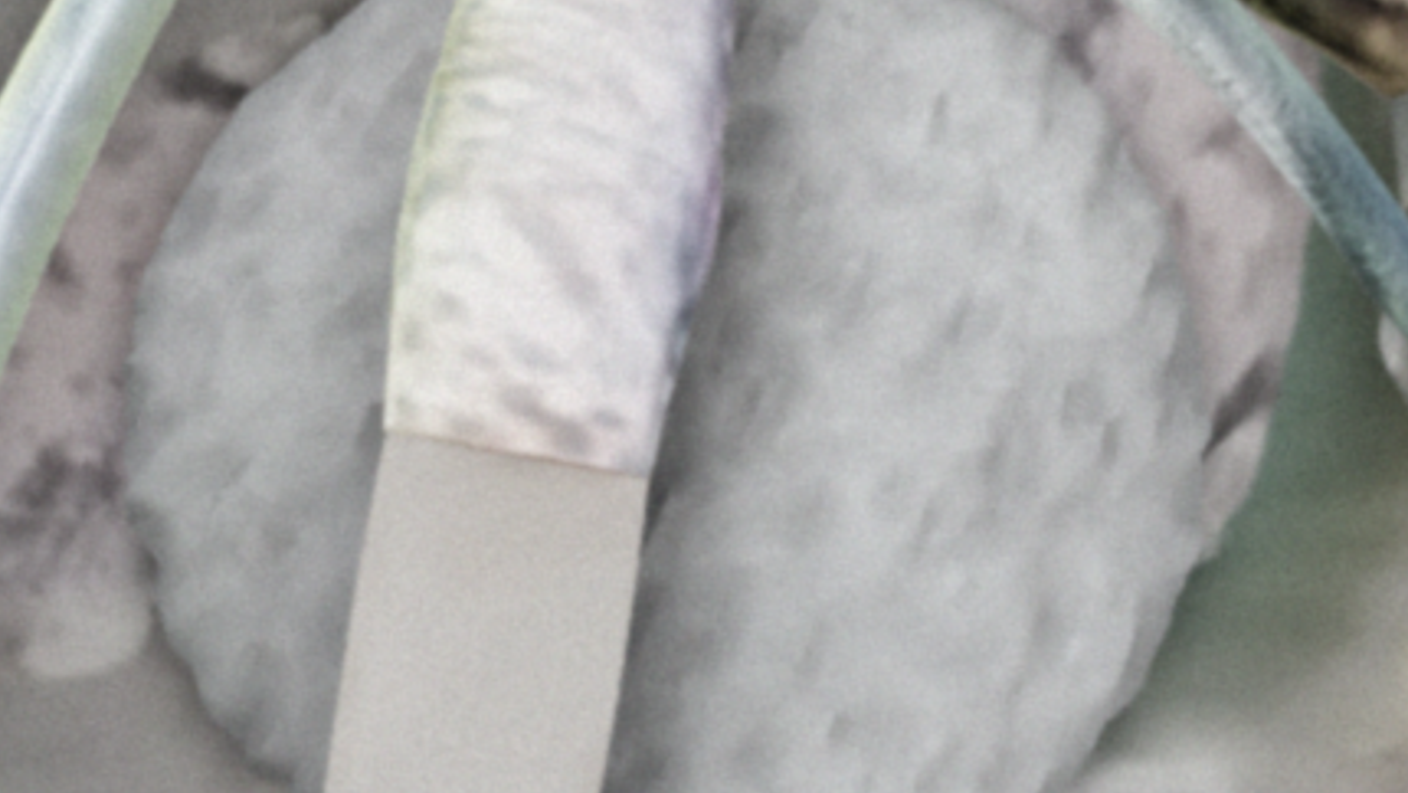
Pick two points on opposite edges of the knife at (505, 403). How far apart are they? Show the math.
Real size ≈ 1.8 cm
Edge pixels: (387, 383), (660, 429)
Size in the image = √((660 - 387)² + (429 - 383)²) = 277 px
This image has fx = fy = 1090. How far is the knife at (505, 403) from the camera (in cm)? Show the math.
Depth = focal length × real size / size in the image = 1090 × 1.8 / 277 = 7.1 cm
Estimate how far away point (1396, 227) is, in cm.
4.5
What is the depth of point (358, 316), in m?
0.091
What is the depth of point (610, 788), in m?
0.077
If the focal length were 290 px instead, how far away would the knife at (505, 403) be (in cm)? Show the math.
Depth = focal length × real size / size in the image = 290 × 1.8 / 277 = 1.9 cm
